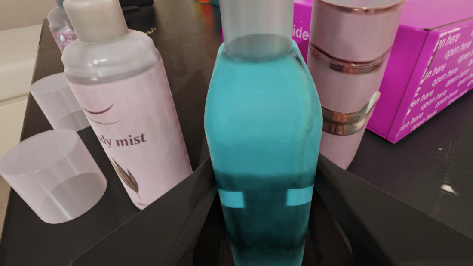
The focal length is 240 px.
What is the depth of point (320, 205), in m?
0.098
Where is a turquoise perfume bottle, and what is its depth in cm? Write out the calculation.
Pixel: (278, 169)
Opposite edges: (211, 160), (318, 156)
Size in pixels = √((318 − 211)² + (160 − 156)²) = 107 px
True size ≈ 3.1 cm
Distance = focal length × true size / size in pixels = 240 × 3.1 / 107 = 7.0 cm
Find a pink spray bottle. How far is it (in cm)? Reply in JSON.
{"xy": [122, 92], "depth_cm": 12.7}
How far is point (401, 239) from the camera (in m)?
0.046
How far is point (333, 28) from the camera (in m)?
0.140
